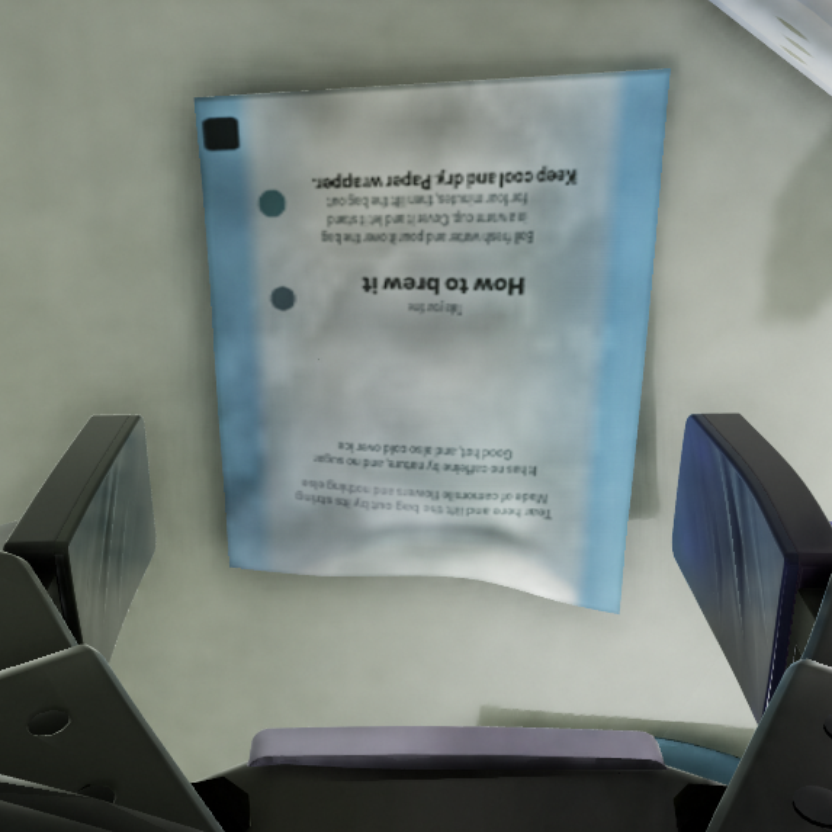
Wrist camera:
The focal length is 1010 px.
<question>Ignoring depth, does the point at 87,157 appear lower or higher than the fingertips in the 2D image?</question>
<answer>higher</answer>
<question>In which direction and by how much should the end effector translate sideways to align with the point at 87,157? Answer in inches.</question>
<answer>1.9 to the left</answer>
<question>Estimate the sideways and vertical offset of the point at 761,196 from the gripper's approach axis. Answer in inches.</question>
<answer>2.0 to the right, then 1.4 up</answer>
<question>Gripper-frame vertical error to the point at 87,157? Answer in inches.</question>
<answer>1.6 up</answer>
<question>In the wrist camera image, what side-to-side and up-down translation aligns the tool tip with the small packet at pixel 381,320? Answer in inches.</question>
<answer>0.2 to the left, then 0.7 up</answer>
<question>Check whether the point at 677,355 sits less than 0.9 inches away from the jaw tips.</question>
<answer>no</answer>
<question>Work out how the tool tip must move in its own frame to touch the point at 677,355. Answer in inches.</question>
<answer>1.6 to the right, then 0.4 up, then 0.6 forward</answer>
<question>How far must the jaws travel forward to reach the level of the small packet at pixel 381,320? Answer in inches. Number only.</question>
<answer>0.4</answer>
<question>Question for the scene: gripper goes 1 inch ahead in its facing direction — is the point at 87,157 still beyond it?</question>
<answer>no</answer>
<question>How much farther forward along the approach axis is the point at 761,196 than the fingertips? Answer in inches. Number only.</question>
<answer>0.6</answer>
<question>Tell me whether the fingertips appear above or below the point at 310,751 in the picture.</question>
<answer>above</answer>
